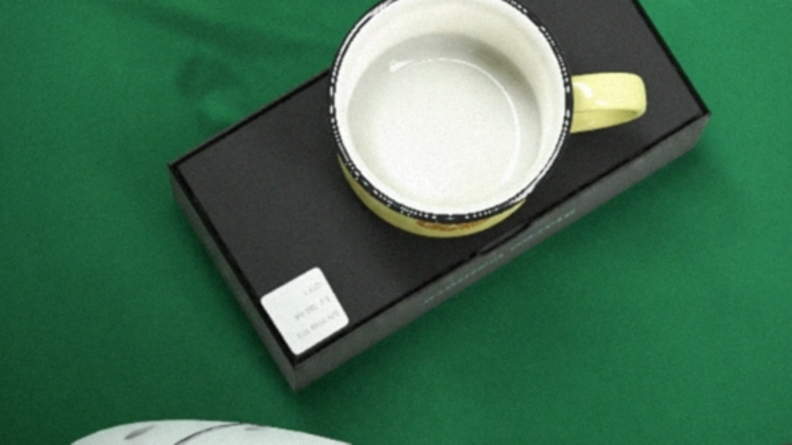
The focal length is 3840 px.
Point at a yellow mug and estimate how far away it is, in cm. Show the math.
Location: (447, 73)
Endpoints: (348, 180), (548, 28)
Span in pixels = sqrt((548 - 348)^2 + (180 - 28)^2) = 251 px
Actual span: about 9.7 cm
Distance = focal length * actual span / span in pixels = 3840 * 9.7 / 251 = 148.4 cm
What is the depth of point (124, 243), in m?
1.62
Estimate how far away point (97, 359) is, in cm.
161.5
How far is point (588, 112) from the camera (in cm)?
154.4
